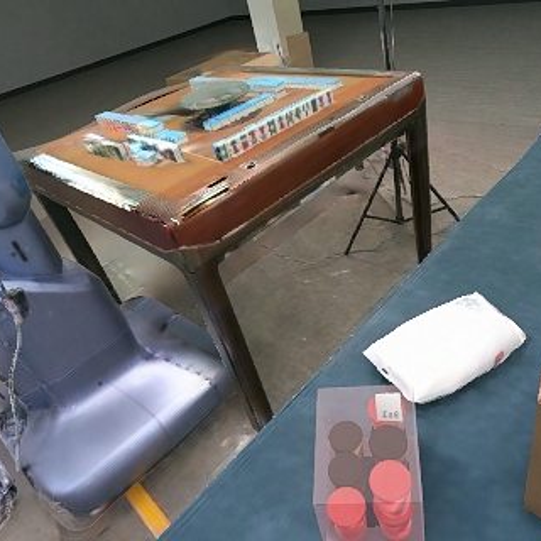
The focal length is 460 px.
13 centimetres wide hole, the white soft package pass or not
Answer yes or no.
yes
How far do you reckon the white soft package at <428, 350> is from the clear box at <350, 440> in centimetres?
15.8 centimetres
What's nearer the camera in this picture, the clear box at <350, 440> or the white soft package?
the clear box
